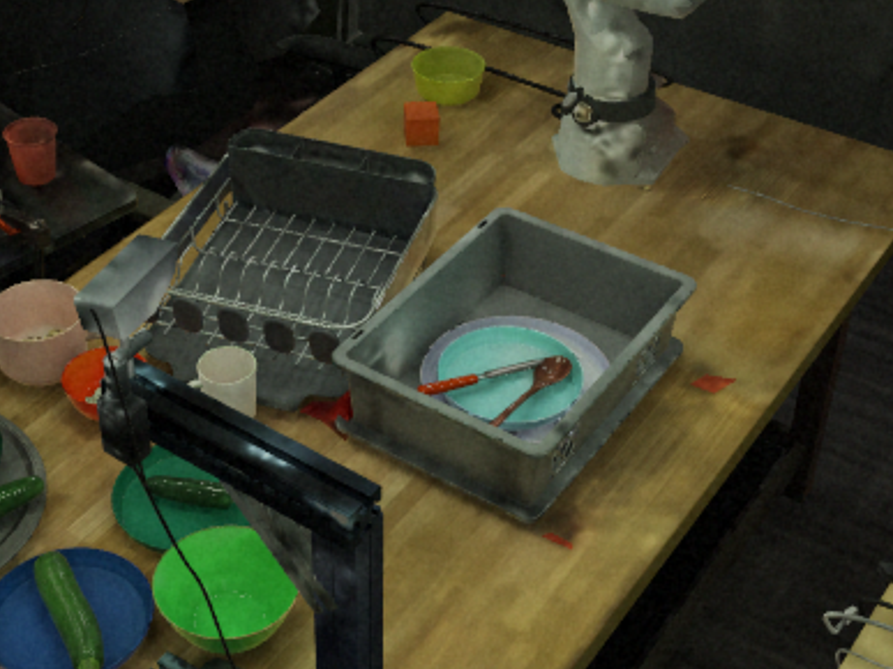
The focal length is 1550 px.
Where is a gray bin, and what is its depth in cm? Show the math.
Position in the image: (453, 441)
Edges: (422, 274), (610, 435)
Apparent size = √((610 − 422)² + (435 − 274)²) = 248 px
Physical size ≈ 30.7 cm
Distance from the camera = focal length × physical size / apparent size = 1550 × 30.7 / 248 = 191.9 cm
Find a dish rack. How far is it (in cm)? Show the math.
Position in the image: (333, 178)
Edges: (228, 163), (428, 203)
Apparent size = √((428 − 228)² + (203 − 163)²) = 204 px
Physical size ≈ 29.6 cm
Distance from the camera = focal length × physical size / apparent size = 1550 × 29.6 / 204 = 224.9 cm
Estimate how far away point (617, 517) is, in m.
1.792
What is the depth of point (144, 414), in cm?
130.0
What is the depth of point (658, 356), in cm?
199.3
